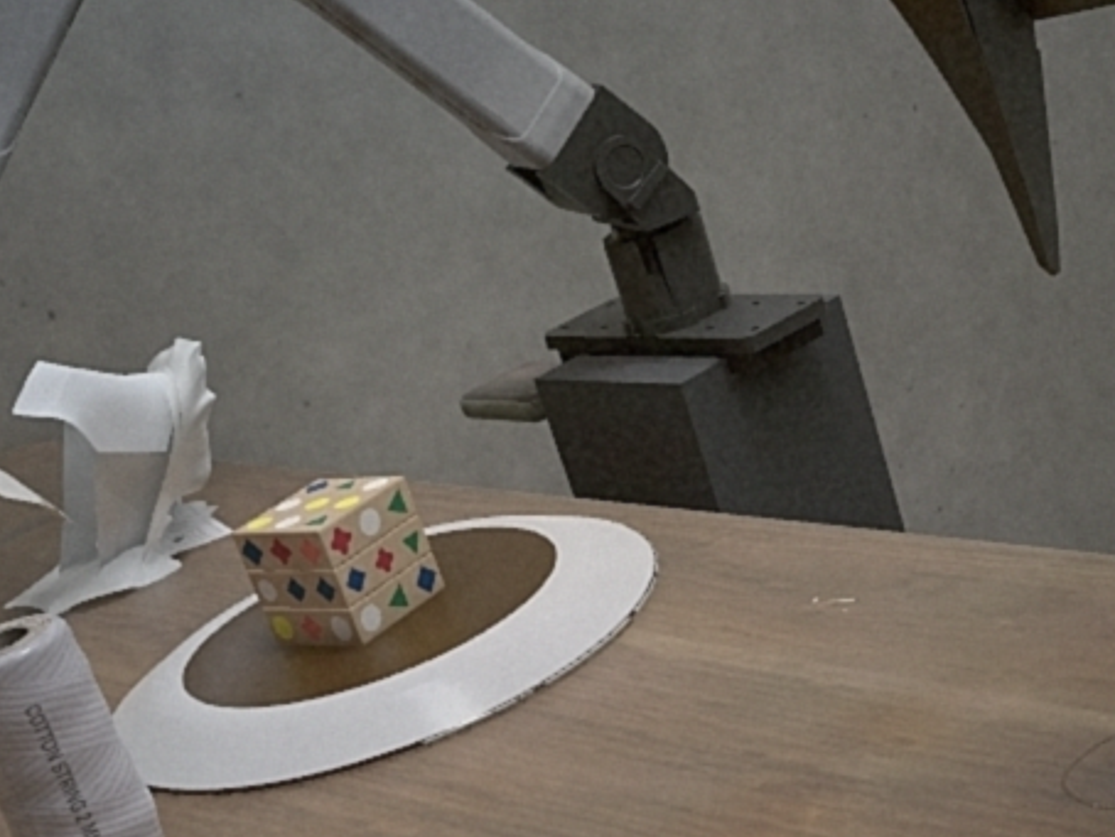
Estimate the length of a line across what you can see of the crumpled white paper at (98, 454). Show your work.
True size ≈ 11.9 cm
Edge pixels: (84, 368), (120, 588)
Size in the image = sqrt((120 - 84)^2 + (588 - 368)^2) = 223 px
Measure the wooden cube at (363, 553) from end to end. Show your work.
True size ≈ 7.8 cm
Edge pixels: (258, 597), (422, 529)
Size in the image = sqrt((422 - 258)^2 + (597 - 529)^2) = 178 px
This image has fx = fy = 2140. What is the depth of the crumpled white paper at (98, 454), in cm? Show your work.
Distance = focal length * true size / size in the image = 2140 * 11.9 / 223 = 114.2 cm
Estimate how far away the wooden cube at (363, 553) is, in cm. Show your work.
Distance = focal length * true size / size in the image = 2140 * 7.8 / 178 = 93.8 cm
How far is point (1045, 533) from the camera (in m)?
2.31
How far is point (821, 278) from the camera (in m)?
2.06
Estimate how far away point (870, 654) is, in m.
0.82
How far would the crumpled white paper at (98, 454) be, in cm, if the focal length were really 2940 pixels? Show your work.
Distance = focal length * true size / size in the image = 2940 * 11.9 / 223 = 156.9 cm
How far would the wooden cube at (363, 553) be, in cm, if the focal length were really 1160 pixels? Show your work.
Distance = focal length * true size / size in the image = 1160 * 7.8 / 178 = 50.8 cm
